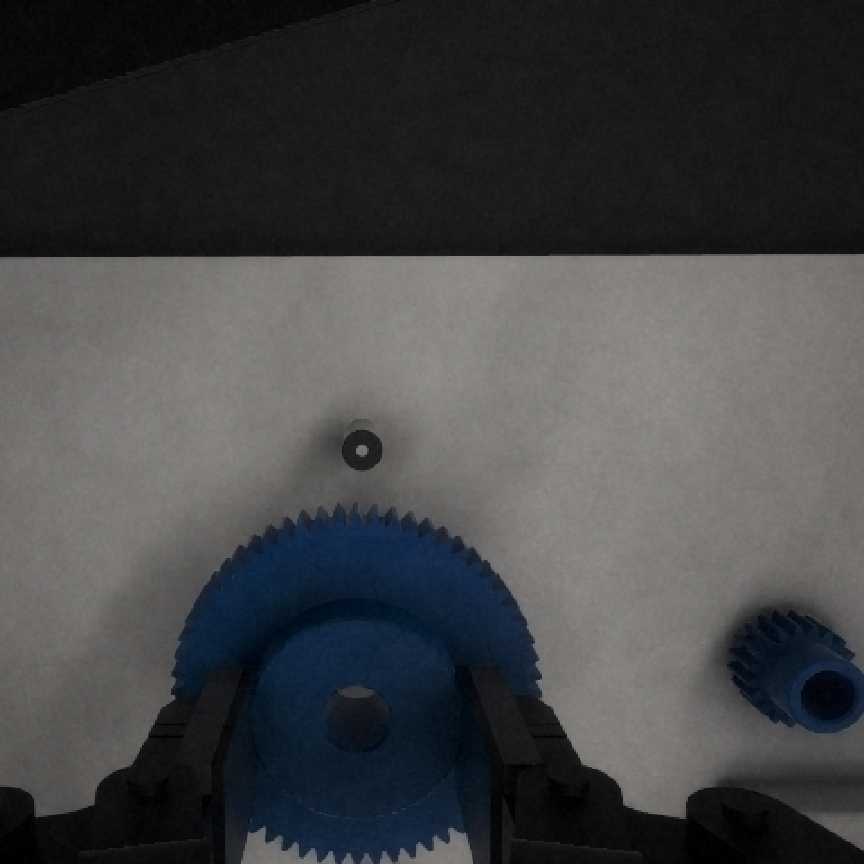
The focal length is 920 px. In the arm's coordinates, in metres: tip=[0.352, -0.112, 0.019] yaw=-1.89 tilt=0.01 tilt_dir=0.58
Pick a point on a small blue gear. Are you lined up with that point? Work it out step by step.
Small blue gear: at (778, 679)
Spot straight below the gripper: (356, 632)
Offset right in the image: about 0.083 m
Offset up in the image: about -0.003 m
Image right, in the arm's axes = (cos(yaw), sin(yaw)) = (cos(-1.89), sin(-1.89)) = (-0.314, -0.949)
Image up, in the arm's axes = (-sin(yaw), cos(yaw)) = (0.949, -0.314)
Move = offset right * image right + offset up * image up = 0.083 * (-0.314, -0.949) + (-0.003) * (0.949, -0.314) = (-0.029, -0.078) m
Goal = tip + move = (0.352, -0.112) + (-0.029, -0.078) = (0.323, -0.190) m
Distance to move = sqrt((-0.029)^2 + (-0.078)^2) = 0.083 m
Lined up (within 0.02 m)? 0.083 >= 0.02, so no
